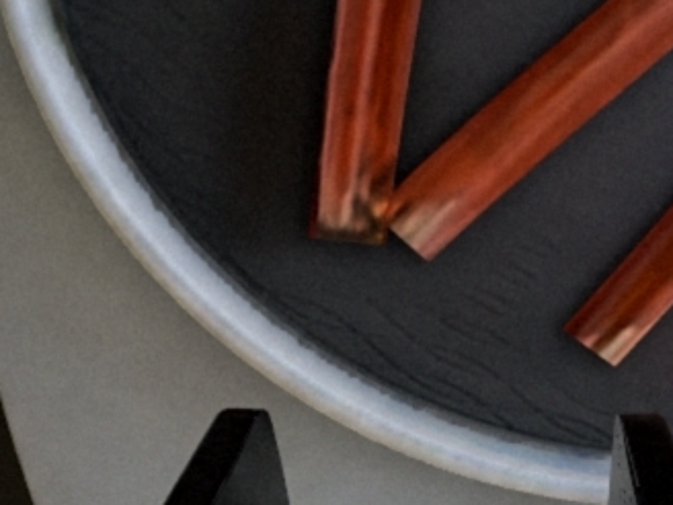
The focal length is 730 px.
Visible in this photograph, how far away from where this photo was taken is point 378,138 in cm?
18.7

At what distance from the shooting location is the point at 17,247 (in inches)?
9.41

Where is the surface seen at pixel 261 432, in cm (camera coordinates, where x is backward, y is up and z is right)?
(-9.7, -2.4, -1.1)

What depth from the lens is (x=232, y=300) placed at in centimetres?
20.6

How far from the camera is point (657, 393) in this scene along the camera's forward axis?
208 millimetres

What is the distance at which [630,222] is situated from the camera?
19.1cm

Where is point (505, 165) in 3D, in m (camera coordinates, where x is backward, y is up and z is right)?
(-0.186, 0.023, 0.044)

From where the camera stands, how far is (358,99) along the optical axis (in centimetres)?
18.5

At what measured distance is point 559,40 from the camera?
17.7 cm

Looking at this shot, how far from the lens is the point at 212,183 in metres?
0.200

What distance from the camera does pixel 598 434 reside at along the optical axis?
0.703 feet

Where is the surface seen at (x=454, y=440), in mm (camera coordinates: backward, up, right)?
(-211, -56, 34)
